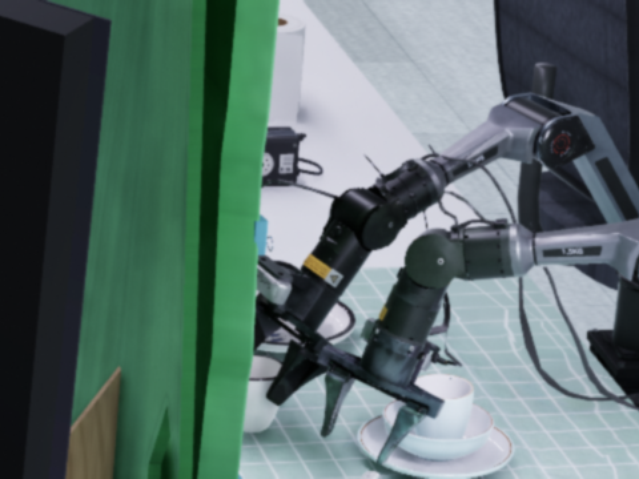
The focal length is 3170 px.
**Question:** What's the z-distance of the point at <545, 335> from the camera, in meters?
**Answer:** 3.98 m.

**Question:** What's the camera's distance to the point at <155, 137>, in meters?
**Answer:** 2.88 m.

**Question:** For this image, is the point at <277, 286> less than 7 m away from the camera?
**Answer:** Yes.

**Question:** Work out how much farther the point at <293, 28> lies from the camera than the point at <534, 232> does. I need it in meters.
**Answer:** 1.30 m.

**Question:** What's the range from the camera to the point at <332, 192>, in meters?
**Answer:** 4.42 m.

**Question:** How far away from the viewer does the point at <163, 471> sit, in meters?
**Answer:** 3.20 m.

**Question:** What's the as-the-crow-flies distance from the point at <163, 471> to the point at <155, 137>, in meters?
**Answer:** 0.46 m.

